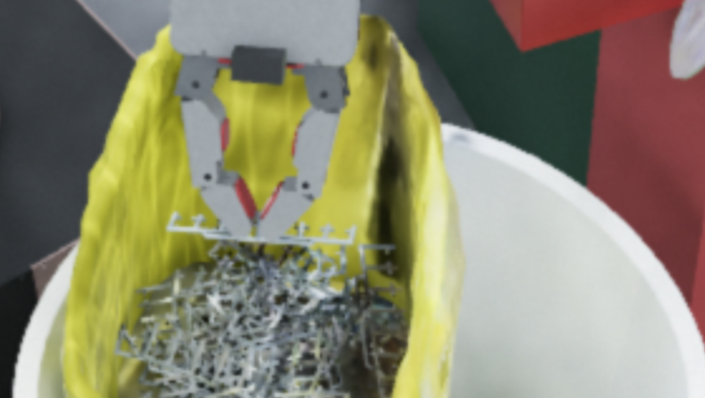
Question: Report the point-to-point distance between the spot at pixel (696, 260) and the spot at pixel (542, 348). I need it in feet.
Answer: 0.5 ft

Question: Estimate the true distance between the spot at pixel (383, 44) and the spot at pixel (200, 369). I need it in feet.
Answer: 1.1 ft

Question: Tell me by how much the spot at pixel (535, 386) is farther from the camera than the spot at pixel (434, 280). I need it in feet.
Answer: 1.2 ft

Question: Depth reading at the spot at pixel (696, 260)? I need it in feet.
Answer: 7.3 ft

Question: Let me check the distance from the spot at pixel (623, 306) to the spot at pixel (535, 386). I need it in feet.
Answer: 0.7 ft

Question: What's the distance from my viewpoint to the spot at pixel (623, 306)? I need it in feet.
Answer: 6.8 ft

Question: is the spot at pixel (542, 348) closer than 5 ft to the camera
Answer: no

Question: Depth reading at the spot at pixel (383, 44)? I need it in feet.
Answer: 6.7 ft

